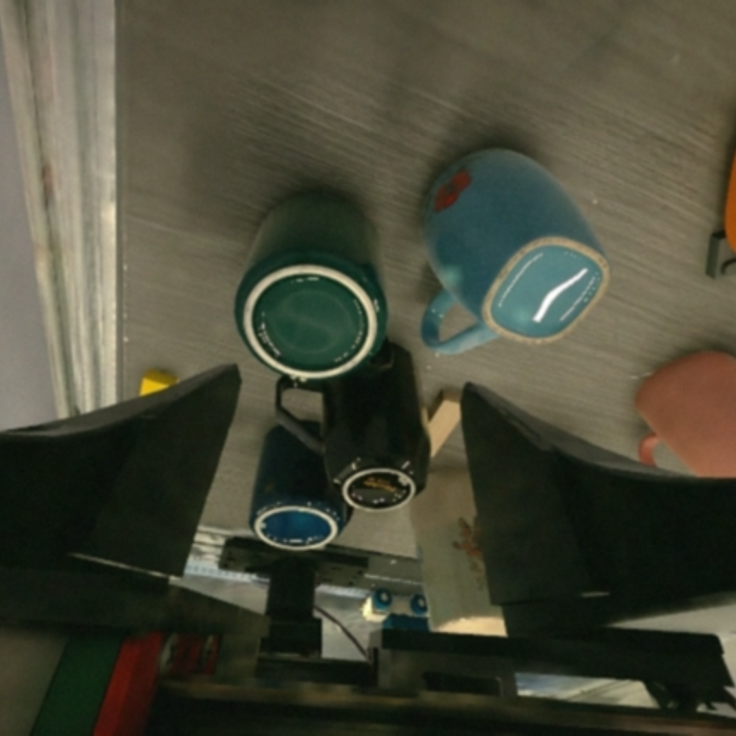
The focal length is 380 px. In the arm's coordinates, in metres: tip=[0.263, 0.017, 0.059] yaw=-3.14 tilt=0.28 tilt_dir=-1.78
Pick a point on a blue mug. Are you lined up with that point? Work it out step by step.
Blue mug: at (474, 212)
Spot straight below the gripper: (350, 292)
Offset right in the image ≈ 0.059 m
Offset up in the image ≈ 0.035 m
Image right, in the arm's axes = (cos(yaw), sin(yaw)) = (cos(-3.14), sin(-3.14)) = (-1.000, -0.002)
Image up, in the arm's axes = (-sin(yaw), cos(yaw)) = (0.002, -1.000)
Move = offset right × image right + offset up × image up = 0.059 × (-1.000, -0.002) + 0.035 × (0.002, -1.000) = (-0.059, -0.035) m
Target = tip + move = (0.263, 0.017) + (-0.059, -0.035) = (0.204, -0.018) m
Distance to move = √((-0.059)² + (-0.035)²) = 0.069 m
Lined up (within 0.02 m)? 0.069 ≥ 0.02, so no
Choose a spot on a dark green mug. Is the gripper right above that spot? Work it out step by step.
Dark green mug: at (322, 288)
Spot straight below the gripper: (350, 292)
Offset right in the image ≈ -0.014 m
Offset up in the image ≈ 0.001 m
Image right, in the arm's axes = (cos(yaw), sin(yaw)) = (cos(-3.14), sin(-3.14)) = (-1.000, -0.002)
Image up, in the arm's axes = (-sin(yaw), cos(yaw)) = (0.002, -1.000)
Move = offset right × image right + offset up × image up = -0.014 × (-1.000, -0.002) + 0.001 × (0.002, -1.000) = (0.014, -0.001) m
Target = tip + move = (0.263, 0.017) + (0.014, -0.001) = (0.277, 0.016) m
Distance to move = √(0.014² + (-0.001)²) = 0.014 m
Lined up (within 0.02 m)? 0.014 < 0.02, so yes
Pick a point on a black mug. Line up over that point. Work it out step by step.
Black mug: at (389, 450)
Spot straight below the gripper: (350, 292)
Offset right in the image ≈ 0.027 m
Offset up in the image ≈ -0.095 m
Image right, in the arm's axes = (cos(yaw), sin(yaw)) = (cos(-3.14), sin(-3.14)) = (-1.000, -0.002)
Image up, in the arm's axes = (-sin(yaw), cos(yaw)) = (0.002, -1.000)
Move = offset right × image right + offset up × image up = 0.027 × (-1.000, -0.002) + (-0.095) × (0.002, -1.000) = (-0.027, 0.095) m
Target = tip + move = (0.263, 0.017) + (-0.027, 0.095) = (0.236, 0.112) m
Distance to move = √((-0.027)² + 0.095²) = 0.099 m
Lined up before the move (within 0.02 m)? 0.099 ≥ 0.02, so no
